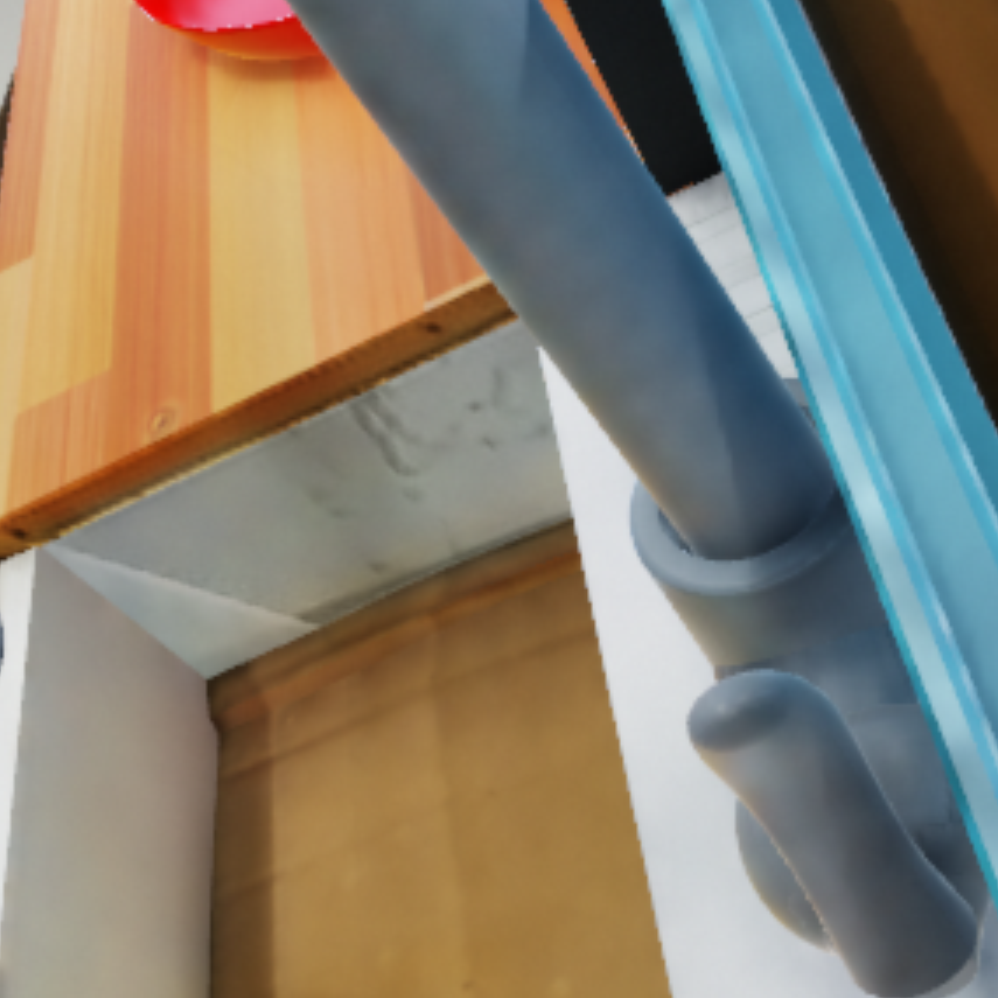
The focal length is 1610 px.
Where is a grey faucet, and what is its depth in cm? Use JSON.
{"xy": [484, 47], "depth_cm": 14.8}
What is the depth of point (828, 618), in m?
0.209
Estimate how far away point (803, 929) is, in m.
0.203
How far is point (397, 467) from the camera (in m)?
0.423
